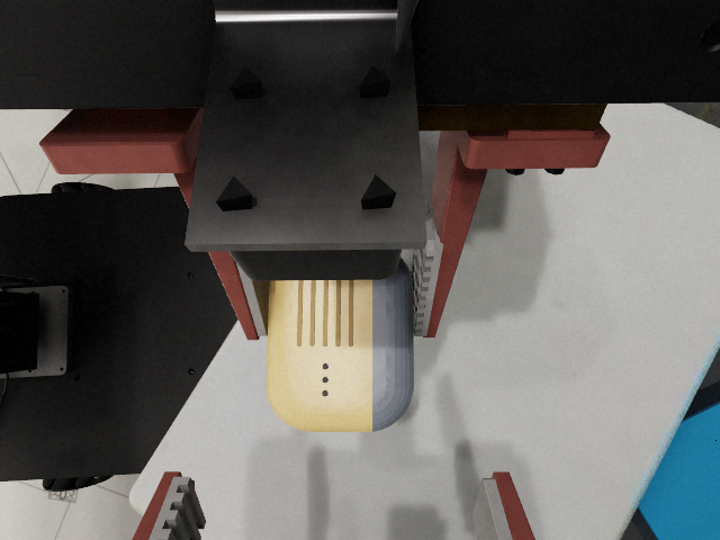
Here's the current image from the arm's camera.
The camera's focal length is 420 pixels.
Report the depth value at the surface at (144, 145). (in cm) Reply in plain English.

The range from the camera to the surface at (144, 145) is 7.8 cm.

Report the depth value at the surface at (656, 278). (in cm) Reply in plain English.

The range from the camera to the surface at (656, 278) is 24.8 cm.

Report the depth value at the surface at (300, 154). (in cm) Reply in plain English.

The range from the camera to the surface at (300, 154) is 5.1 cm.

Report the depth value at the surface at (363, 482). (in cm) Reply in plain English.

The range from the camera to the surface at (363, 482) is 24.5 cm.

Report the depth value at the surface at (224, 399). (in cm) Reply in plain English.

The range from the camera to the surface at (224, 399) is 26.0 cm.

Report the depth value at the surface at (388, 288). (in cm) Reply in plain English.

The range from the camera to the surface at (388, 288) is 13.3 cm.

